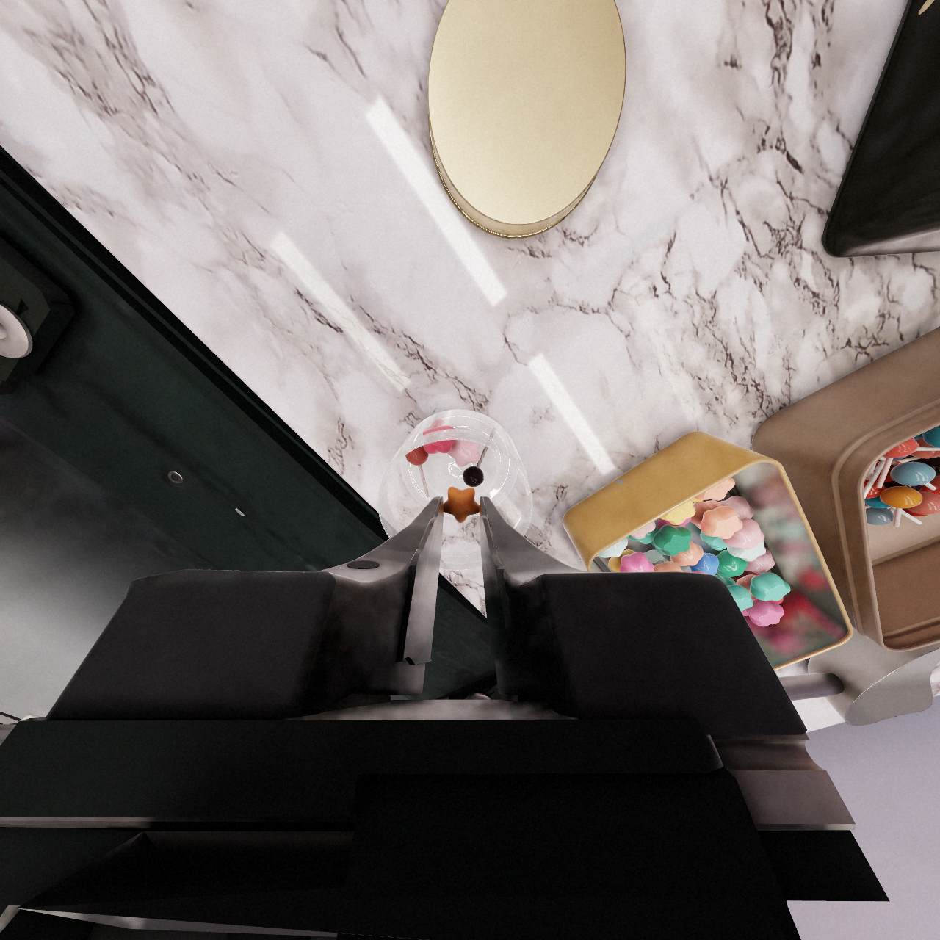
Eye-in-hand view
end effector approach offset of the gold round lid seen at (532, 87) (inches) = 4.5
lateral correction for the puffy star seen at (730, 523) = right
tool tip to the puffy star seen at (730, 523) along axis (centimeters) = 0.7
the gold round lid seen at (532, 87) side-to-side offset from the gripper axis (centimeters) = right: 3.1
